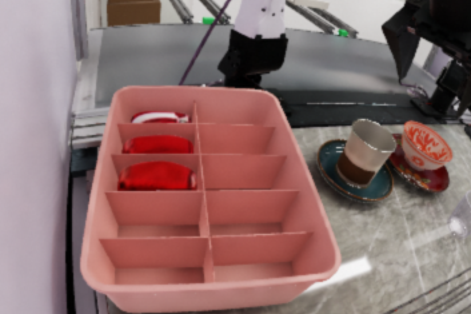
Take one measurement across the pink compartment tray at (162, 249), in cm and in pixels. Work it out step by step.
Physical size ≈ 24.1 cm
Edges: (89, 199), (319, 199)
Size in pixels = 319 − 89 = 230 px
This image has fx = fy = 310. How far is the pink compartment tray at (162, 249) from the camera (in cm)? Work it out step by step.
Distance = focal length × physical size ÷ size in pixels = 310 × 24.1 ÷ 230 = 32.5 cm
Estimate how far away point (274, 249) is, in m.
0.34
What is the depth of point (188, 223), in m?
0.38
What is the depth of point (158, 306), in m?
0.29
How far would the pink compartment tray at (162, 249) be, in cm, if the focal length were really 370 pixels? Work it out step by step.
Distance = focal length × physical size ÷ size in pixels = 370 × 24.1 ÷ 230 = 38.8 cm
